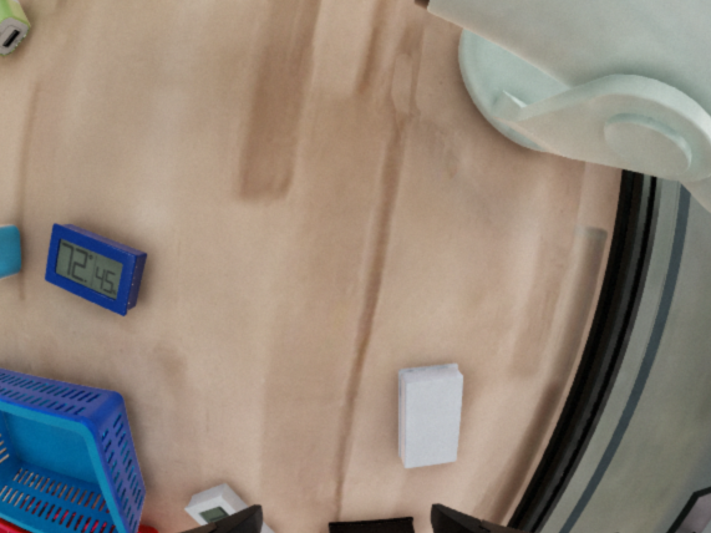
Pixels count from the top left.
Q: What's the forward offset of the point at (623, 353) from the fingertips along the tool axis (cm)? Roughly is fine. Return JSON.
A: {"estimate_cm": 2}
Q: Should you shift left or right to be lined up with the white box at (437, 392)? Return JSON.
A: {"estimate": "right"}
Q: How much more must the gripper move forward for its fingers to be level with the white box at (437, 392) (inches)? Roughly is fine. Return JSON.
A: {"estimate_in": 1}
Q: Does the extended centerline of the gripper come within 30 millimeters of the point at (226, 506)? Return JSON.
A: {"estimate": false}
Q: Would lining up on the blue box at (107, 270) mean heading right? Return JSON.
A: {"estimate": false}
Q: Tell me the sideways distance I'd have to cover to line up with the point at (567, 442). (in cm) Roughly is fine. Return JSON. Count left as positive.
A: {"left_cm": -14}
